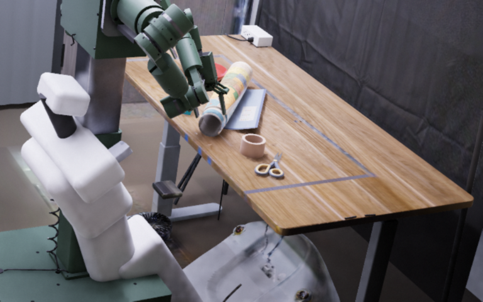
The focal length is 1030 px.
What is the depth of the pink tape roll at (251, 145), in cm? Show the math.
Real size ≈ 7.8 cm
Opposite edges: (240, 143), (264, 147)
Size in pixels = √((264 − 240)² + (147 − 143)²) = 24 px
Depth = focal length × real size / size in pixels = 1030 × 7.8 / 24 = 334.8 cm
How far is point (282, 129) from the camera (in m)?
3.57
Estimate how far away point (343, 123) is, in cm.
370.0
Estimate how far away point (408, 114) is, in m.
3.68
